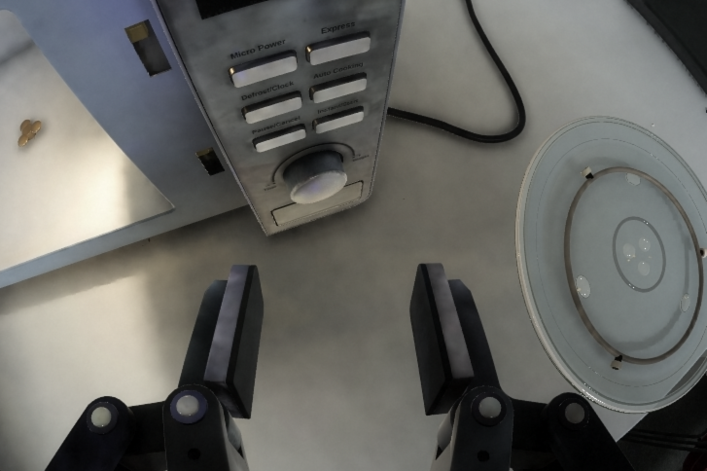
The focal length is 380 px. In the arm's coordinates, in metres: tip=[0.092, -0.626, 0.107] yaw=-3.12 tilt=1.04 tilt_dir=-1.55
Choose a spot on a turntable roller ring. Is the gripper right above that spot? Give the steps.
Turntable roller ring: pixel (617, 361)
Where the gripper would land: (337, 324)
Gap right in the picture ~ 0.207 m
Gap up in the picture ~ -0.050 m
Picture right, in the arm's axes = (cos(yaw), sin(yaw)) = (cos(-3.12), sin(-3.12)) = (-1.000, -0.022)
Picture up, in the arm's axes = (-sin(yaw), cos(yaw)) = (0.022, -1.000)
Move = gap right * picture right + gap up * picture up = 0.207 * (-1.000, -0.022) + (-0.050) * (0.022, -1.000) = (-0.208, 0.045) m
New position = tip + move = (0.092, -0.626) + (-0.208, 0.045) = (-0.116, -0.581) m
Distance to move = sqrt((-0.208)**2 + 0.045**2) = 0.213 m
Lined up (within 0.02 m)? 0.213 >= 0.02, so no
